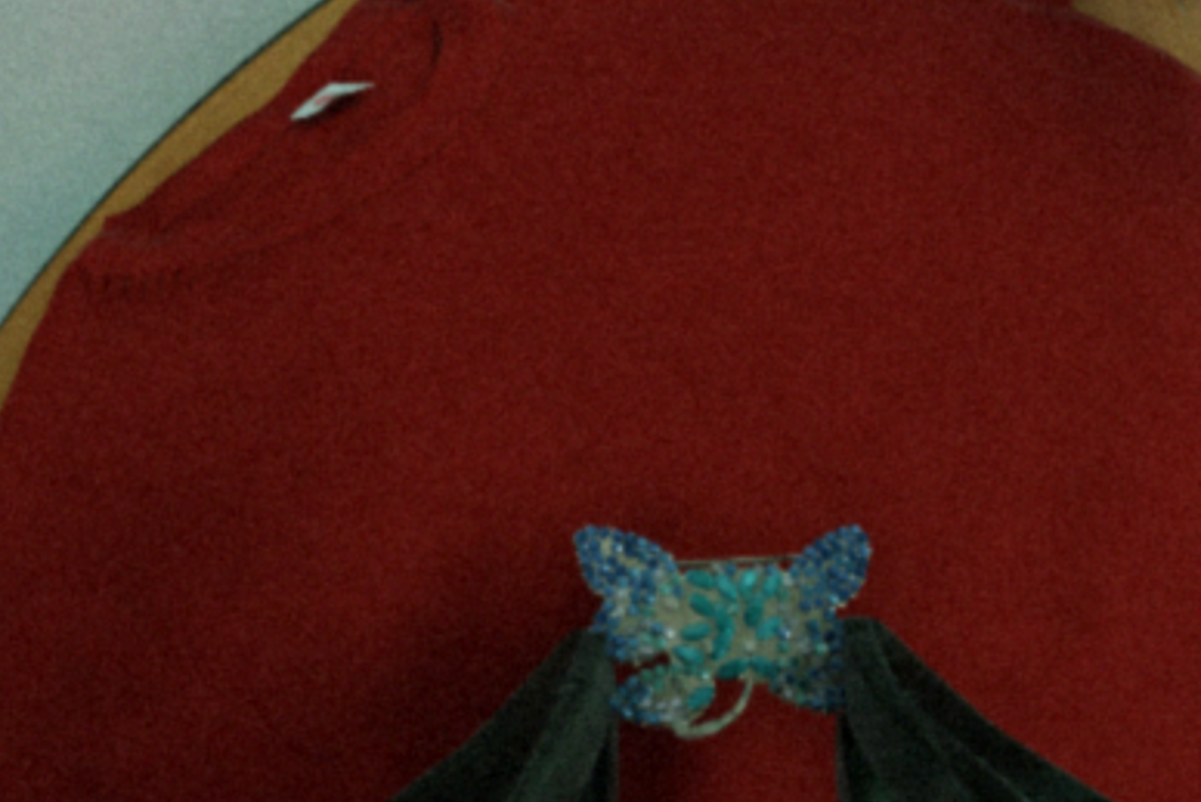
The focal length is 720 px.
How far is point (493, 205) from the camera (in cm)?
17.1
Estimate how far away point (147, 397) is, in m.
0.140
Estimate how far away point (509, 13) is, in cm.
21.2
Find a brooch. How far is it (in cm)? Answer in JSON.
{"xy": [766, 617], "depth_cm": 9.2}
